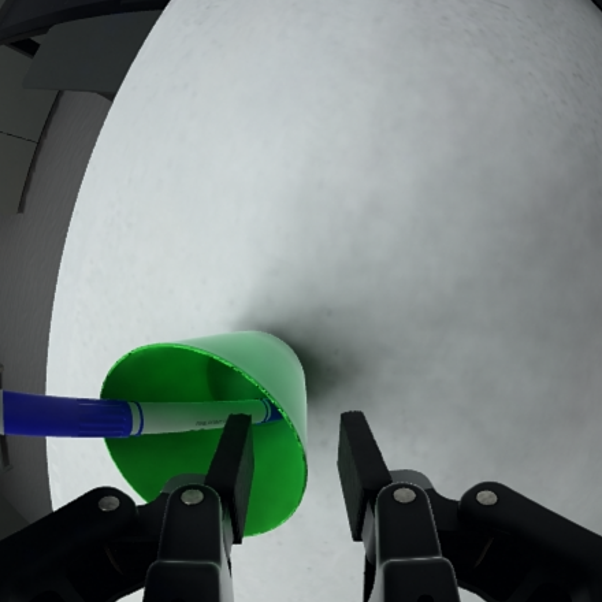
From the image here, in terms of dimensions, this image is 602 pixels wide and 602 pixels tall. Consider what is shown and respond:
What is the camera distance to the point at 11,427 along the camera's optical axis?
0.200 feet

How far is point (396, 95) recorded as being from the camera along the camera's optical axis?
137 mm

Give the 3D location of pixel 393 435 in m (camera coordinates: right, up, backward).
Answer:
(0.051, -0.074, -0.161)

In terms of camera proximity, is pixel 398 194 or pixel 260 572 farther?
pixel 260 572

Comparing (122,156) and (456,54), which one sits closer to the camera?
(456,54)

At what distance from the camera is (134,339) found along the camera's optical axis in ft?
0.591

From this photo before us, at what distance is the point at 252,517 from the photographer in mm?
102

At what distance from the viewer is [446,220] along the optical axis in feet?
0.469

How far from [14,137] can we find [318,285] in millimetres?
1763

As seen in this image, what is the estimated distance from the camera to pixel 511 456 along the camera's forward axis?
5.96 inches

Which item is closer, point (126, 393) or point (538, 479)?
point (126, 393)

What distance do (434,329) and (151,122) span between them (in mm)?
200

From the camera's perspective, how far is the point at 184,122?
0.157 meters

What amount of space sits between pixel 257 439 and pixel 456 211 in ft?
0.494

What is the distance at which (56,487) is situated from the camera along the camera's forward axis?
0.228 meters

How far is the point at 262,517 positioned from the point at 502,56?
256 mm

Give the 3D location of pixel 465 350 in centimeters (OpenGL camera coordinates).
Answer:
(8.4, -2.6, -14.9)

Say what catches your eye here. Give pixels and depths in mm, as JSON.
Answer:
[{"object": "marker", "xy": [216, 413], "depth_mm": 124}]
